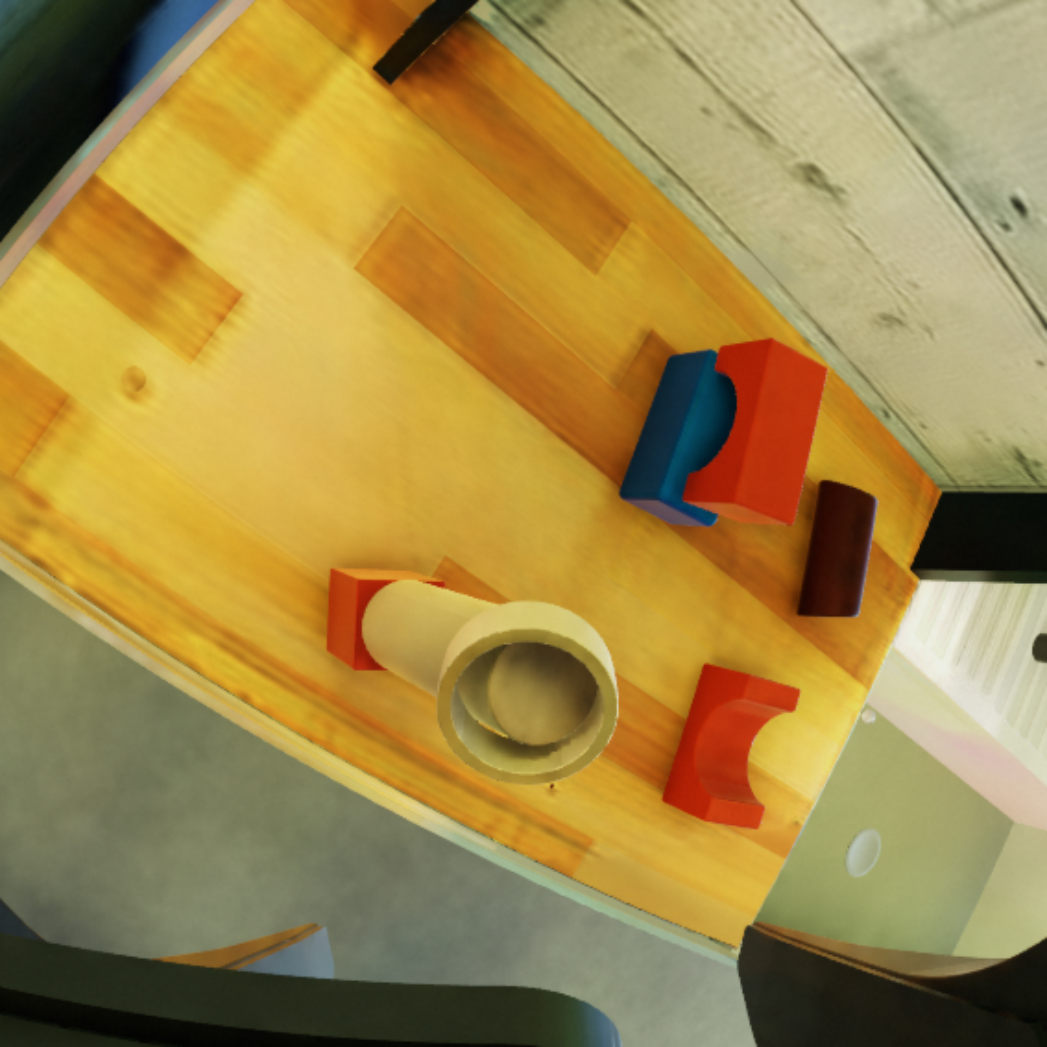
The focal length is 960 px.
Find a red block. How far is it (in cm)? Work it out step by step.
Position in the image: (765, 469)
Opposite edges: (735, 520), (779, 341)
Span in pixels = √((779 − 735)² + (520 − 341)²) = 184 px
Real span ≈ 6.6 cm
Distance from the camera = focal length × real span / span in pixels = 960 × 6.6 / 184 = 34.4 cm
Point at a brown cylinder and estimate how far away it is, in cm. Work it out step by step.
Position in the image: (833, 580)
Opposite edges: (827, 616), (849, 486)
Span in pixels = √((849 − 827)² + (616 − 486)²) = 132 px
Real span ≈ 5.6 cm
Distance from the camera = focal length × real span / span in pixels = 960 × 5.6 / 132 = 40.7 cm
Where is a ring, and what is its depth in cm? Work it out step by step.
Position in the image: (471, 745)
Opposite edges: (438, 693), (616, 693)
Span in pixels = 616 − 438 = 178 px
Real span ≈ 3.8 cm
Distance from the camera = focal length × real span / span in pixels = 960 × 3.8 / 178 = 20.5 cm
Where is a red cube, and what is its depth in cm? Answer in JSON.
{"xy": [349, 599], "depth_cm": 28.4}
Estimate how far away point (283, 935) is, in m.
0.120
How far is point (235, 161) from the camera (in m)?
0.294
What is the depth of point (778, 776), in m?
0.402
